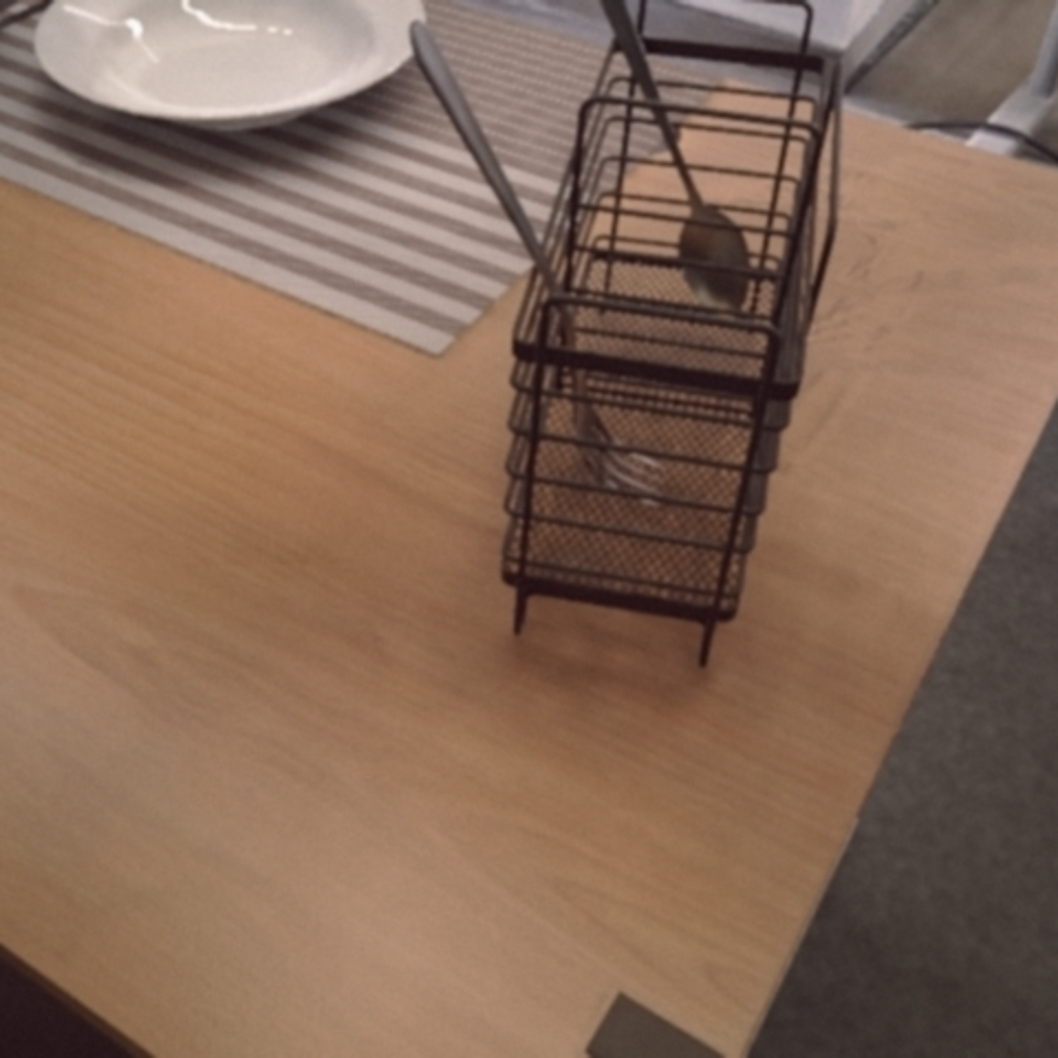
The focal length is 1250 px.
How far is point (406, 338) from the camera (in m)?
0.550
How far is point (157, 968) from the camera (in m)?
0.355
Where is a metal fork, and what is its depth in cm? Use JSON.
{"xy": [503, 190], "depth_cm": 34.8}
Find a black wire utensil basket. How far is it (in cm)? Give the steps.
Position in the image: (770, 397)
Edges: (527, 287), (806, 351)
Size in pixels = √((806 − 527)² + (351 − 287)²) = 286 px
Physical size ≈ 8.3 cm
Depth = focal length × physical size / size in pixels = 1250 × 8.3 / 286 = 36.3 cm
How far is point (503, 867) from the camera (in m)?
0.376
